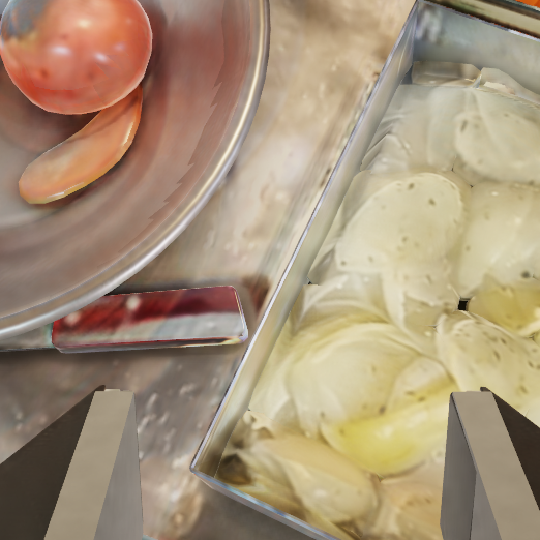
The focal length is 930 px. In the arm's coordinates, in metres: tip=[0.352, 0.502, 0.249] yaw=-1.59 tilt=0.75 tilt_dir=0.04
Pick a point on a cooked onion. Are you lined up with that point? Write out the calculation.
Cooked onion: pixel (493, 362)
Going straight down, the gripper lands at: (311, 526)
Gap right in the image ≈ 0.070 m
Gap up in the image ≈ 0.061 m
Image right, in the arm's axes = (cos(yaw), sin(yaw)) = (cos(-1.59), sin(-1.59)) = (-0.019, -1.000)
Image up, in the arm's axes = (-sin(yaw), cos(yaw)) = (1.000, -0.019)
Move = gap right × image right + gap up × image up = 0.070 × (-0.019, -1.000) + 0.061 × (1.000, -0.019) = (0.060, -0.071) m
Goal = tip + move = (0.352, 0.502) + (0.060, -0.071) = (0.412, 0.431) m
Distance to move = √(0.060² + (-0.071)²) = 0.093 m
Lined up (within 0.02 m)? 0.093 ≥ 0.02, so no
